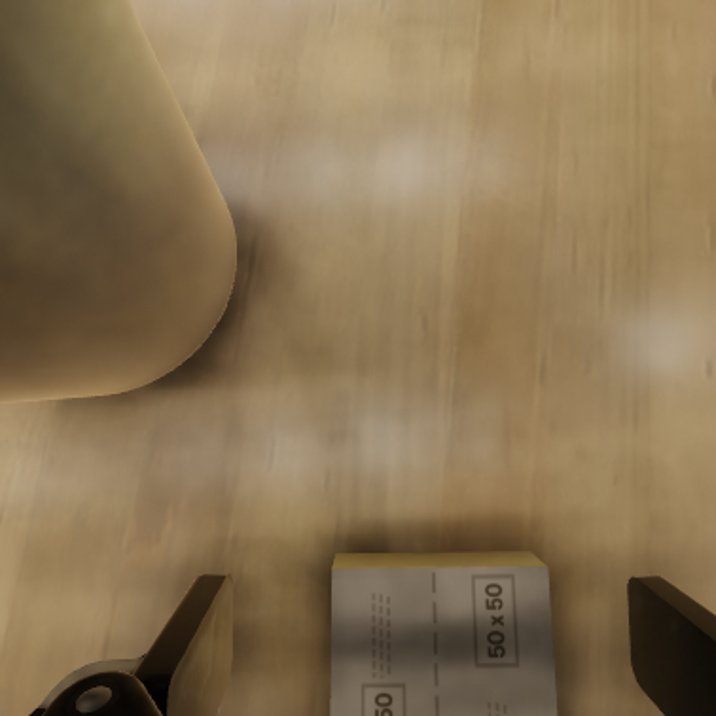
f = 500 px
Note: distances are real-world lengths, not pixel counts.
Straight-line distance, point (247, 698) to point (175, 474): 0.06 metres.
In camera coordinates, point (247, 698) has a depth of 0.13 metres.
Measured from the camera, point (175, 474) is 0.13 metres away.
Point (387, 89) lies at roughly 0.14 metres from the camera.
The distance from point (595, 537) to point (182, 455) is 0.11 metres.
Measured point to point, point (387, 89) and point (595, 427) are 0.11 metres apart.
